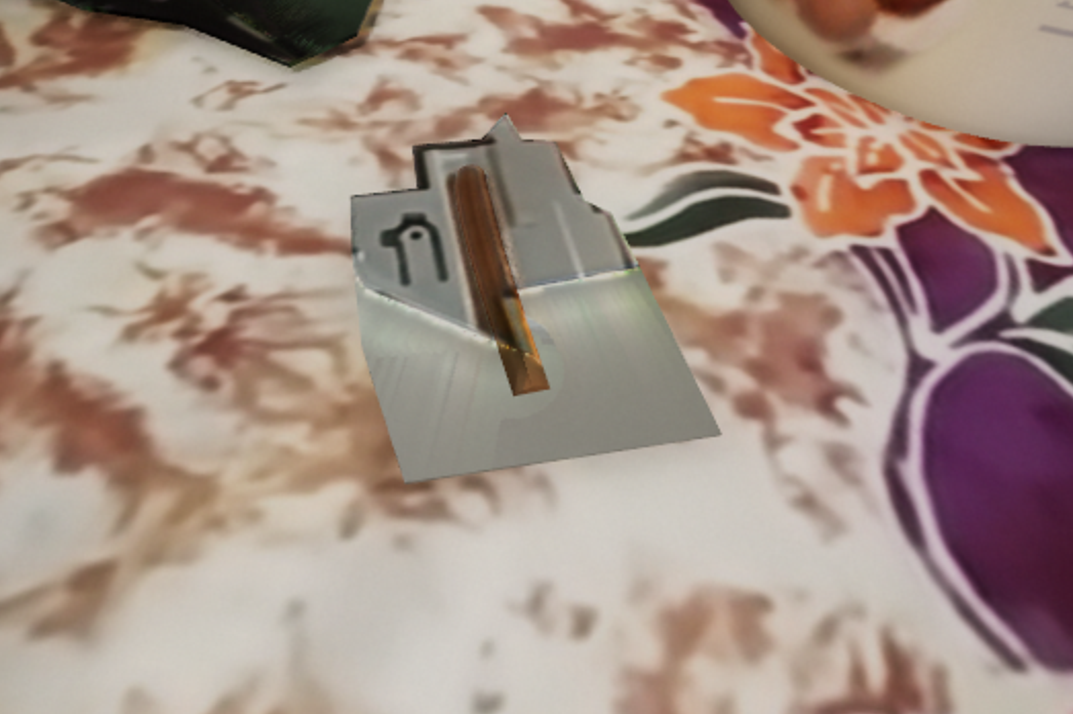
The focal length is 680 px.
Tell me if the silver metal plate is wider than 20 millimeters.
1) No
2) Yes
Answer:
2
Tell me the distance from the viewpoint to the silver metal plate.
1) 28 millimeters
2) 57 millimeters
3) 115 millimeters
4) 14 millimeters
Answer:
3
